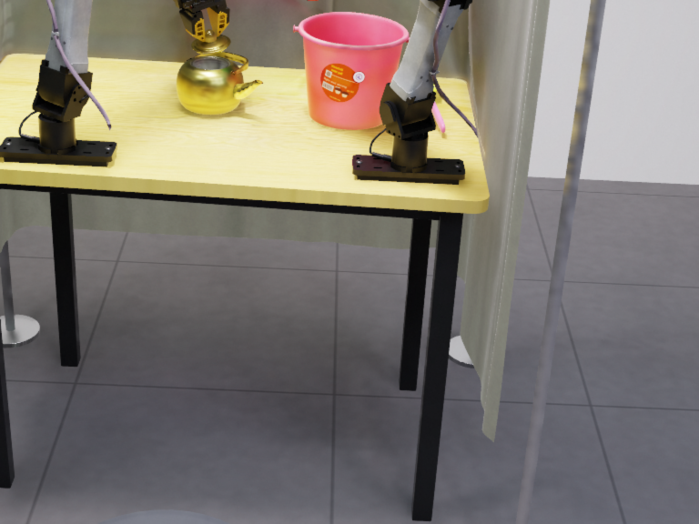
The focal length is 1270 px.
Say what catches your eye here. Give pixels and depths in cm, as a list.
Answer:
- pink plastic bucket (352, 59): 236.3 cm
- gold teapot lid (205, 47): 244.7 cm

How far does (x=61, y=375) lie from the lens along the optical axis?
2979mm

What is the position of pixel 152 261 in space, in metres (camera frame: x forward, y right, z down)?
(3.490, -0.540, -0.001)

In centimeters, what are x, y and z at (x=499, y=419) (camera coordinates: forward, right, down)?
(291.0, 34.2, 36.1)

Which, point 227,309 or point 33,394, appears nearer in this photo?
point 33,394

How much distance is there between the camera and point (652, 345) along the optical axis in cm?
323.4

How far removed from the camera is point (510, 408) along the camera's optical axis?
2.954 m

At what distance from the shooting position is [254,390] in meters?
2.963

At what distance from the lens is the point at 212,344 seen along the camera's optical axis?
123.30 inches

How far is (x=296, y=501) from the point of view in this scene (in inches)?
102.98

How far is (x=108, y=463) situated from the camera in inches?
106.12

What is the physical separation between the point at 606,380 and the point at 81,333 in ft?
4.229

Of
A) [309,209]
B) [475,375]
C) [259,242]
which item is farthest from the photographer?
[259,242]

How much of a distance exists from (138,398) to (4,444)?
42.2cm

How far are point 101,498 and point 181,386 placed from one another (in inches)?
17.02

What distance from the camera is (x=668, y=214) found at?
392.7cm

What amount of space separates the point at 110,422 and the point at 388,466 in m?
0.624

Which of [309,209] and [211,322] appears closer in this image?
[309,209]
